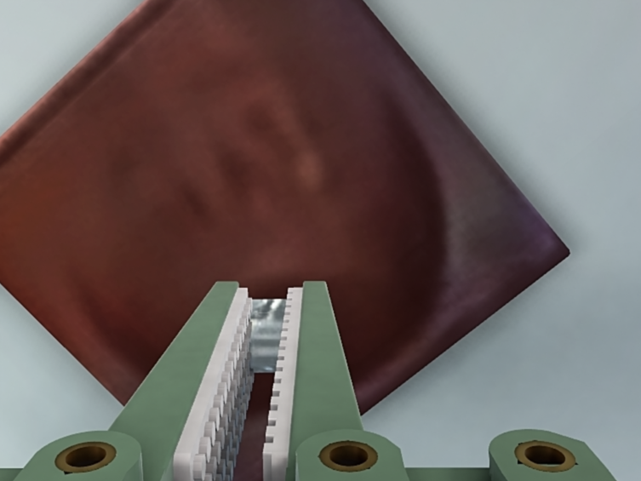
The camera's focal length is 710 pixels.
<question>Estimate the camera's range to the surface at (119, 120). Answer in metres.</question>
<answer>0.153 metres.</answer>
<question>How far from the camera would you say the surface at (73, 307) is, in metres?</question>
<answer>0.163 metres.</answer>
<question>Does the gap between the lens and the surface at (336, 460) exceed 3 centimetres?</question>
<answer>Yep.</answer>
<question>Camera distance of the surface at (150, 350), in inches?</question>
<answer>6.5 inches.</answer>
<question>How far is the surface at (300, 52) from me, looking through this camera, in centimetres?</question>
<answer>15.0 centimetres.</answer>
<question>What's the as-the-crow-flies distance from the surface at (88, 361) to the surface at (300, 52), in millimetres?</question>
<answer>86 millimetres.</answer>
